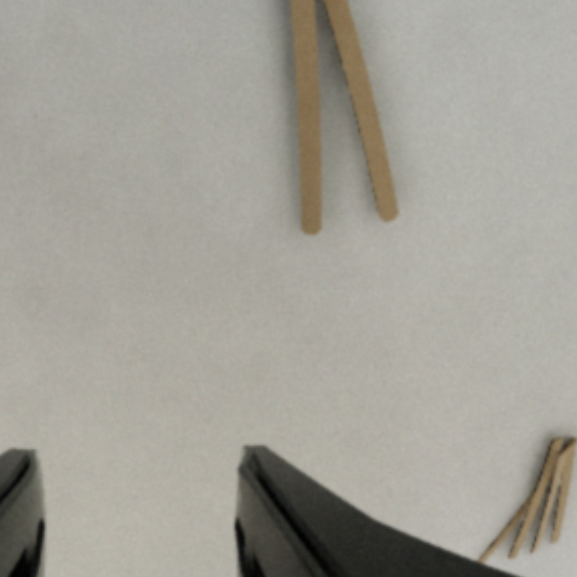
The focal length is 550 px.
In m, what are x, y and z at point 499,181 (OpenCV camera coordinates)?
(0.053, -0.024, 0.131)

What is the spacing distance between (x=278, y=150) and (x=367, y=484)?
137mm

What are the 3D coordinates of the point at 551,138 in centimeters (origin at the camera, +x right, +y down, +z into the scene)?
(6.8, -3.3, 12.6)

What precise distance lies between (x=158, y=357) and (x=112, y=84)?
0.078 meters

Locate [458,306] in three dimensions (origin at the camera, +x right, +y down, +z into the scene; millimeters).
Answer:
(48, 7, 153)

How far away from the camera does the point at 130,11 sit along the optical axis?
3.82 inches

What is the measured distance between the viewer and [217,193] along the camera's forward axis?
12.4cm

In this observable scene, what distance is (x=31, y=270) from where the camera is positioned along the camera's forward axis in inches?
5.18

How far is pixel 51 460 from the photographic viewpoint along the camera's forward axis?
18.1 cm

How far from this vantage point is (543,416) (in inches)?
7.57

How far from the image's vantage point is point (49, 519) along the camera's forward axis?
8.15 inches

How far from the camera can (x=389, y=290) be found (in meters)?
0.146

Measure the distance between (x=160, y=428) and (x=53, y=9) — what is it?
12.8 cm

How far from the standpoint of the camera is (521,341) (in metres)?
0.166

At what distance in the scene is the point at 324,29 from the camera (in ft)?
0.342
